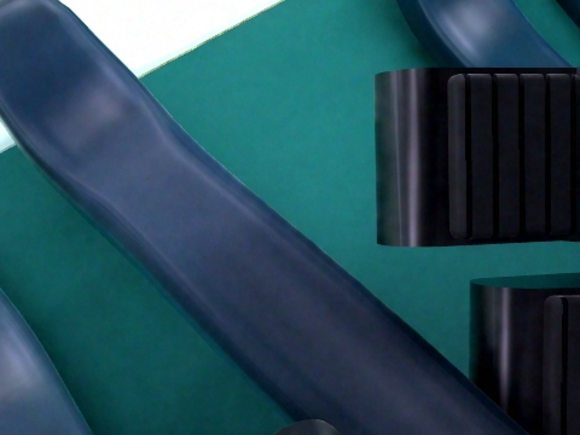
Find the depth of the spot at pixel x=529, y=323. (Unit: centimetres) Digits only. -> 10.5
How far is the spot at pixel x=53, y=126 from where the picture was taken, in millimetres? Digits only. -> 145
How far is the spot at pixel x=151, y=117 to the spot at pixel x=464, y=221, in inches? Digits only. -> 2.7
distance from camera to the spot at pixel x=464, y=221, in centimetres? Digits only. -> 9.9
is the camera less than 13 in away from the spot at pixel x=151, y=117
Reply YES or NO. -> YES
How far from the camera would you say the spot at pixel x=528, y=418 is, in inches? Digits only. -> 4.2
